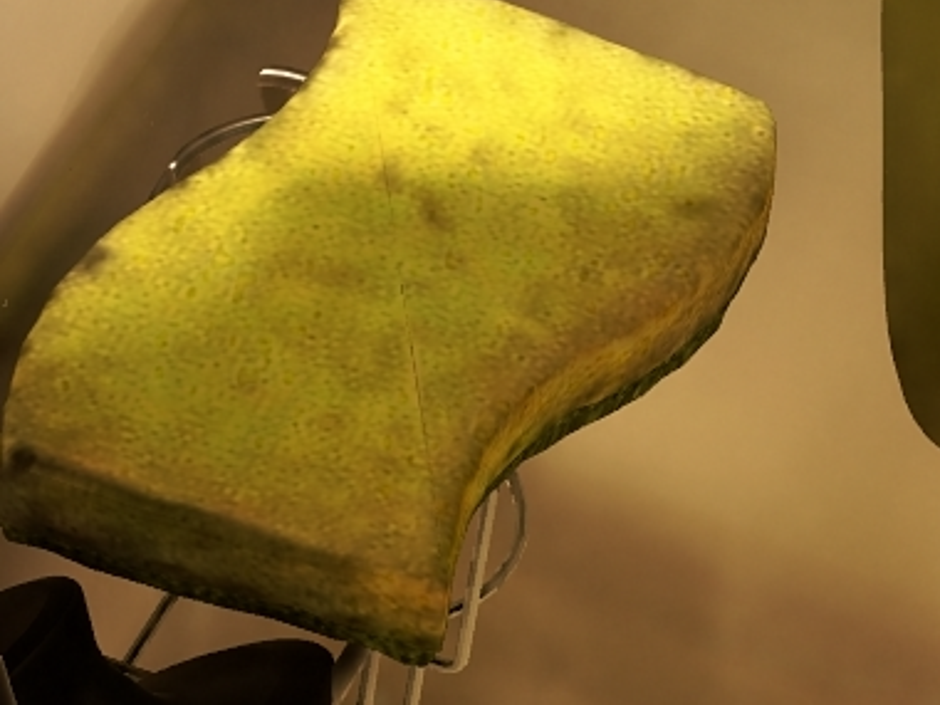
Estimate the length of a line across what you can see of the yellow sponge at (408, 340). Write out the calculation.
True size ≈ 6.6 cm
Endpoints: (205, 166), (539, 453)
Apparent size = √((539 − 205)² + (453 − 166)²) = 440 px
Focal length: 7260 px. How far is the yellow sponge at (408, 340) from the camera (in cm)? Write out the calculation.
Distance = focal length × true size ÷ apparent size = 7260 × 6.6 ÷ 440 = 108.9 cm
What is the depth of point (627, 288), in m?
1.05
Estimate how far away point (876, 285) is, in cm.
114.7
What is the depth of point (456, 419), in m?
1.03
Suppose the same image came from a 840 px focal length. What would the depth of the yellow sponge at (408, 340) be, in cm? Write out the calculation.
Distance = focal length × true size ÷ apparent size = 840 × 6.6 ÷ 440 = 12.6 cm
